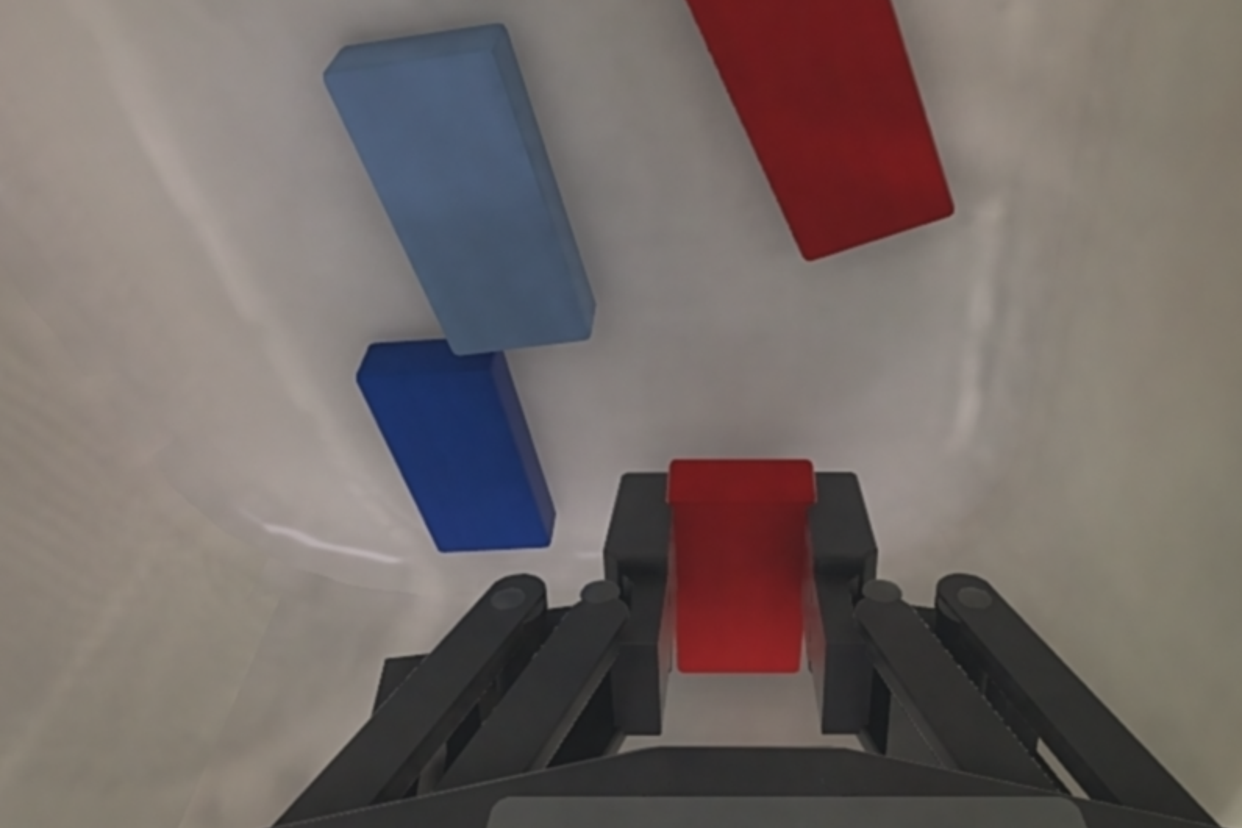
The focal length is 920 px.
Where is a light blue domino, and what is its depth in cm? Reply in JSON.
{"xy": [458, 128], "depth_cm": 10.3}
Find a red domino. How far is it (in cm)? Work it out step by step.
Pixel: (819, 144)
Endpoints: (726, 89), (901, 31)
Apparent size = √((901 - 726)² + (89 - 31)²) = 184 px
Actual size ≈ 1.9 cm
Distance from the camera = focal length × actual size / apparent size = 920 × 1.9 / 184 = 9.5 cm
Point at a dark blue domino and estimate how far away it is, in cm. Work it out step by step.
Pixel: (499, 481)
Endpoints: (397, 465), (527, 423)
Apparent size = √((527 - 397)² + (465 - 423)²) = 137 px
Actual size ≈ 2.1 cm
Distance from the camera = focal length × actual size / apparent size = 920 × 2.1 / 137 = 14.1 cm
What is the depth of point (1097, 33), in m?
0.099
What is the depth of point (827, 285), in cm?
12.8
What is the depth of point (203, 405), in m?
0.143
